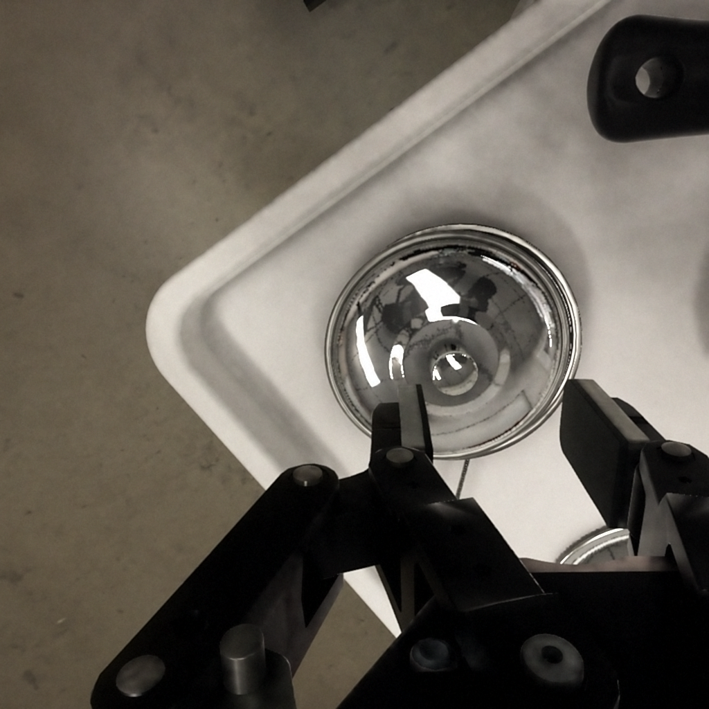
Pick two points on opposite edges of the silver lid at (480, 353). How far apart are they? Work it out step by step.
Real span ≈ 9.4 cm
Edge pixels: (334, 305), (561, 380)
Apparent span = √((561 - 334)² + (380 - 305)²) = 239 px
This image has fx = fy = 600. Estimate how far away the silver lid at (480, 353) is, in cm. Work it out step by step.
Depth = focal length · real span / apparent span = 600 · 9.4 / 239 = 23.6 cm
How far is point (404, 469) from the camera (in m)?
0.116
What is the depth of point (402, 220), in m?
0.248
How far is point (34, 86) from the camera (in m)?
0.920
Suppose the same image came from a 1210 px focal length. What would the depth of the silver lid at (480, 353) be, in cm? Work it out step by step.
Depth = focal length · real span / apparent span = 1210 · 9.4 / 239 = 47.6 cm
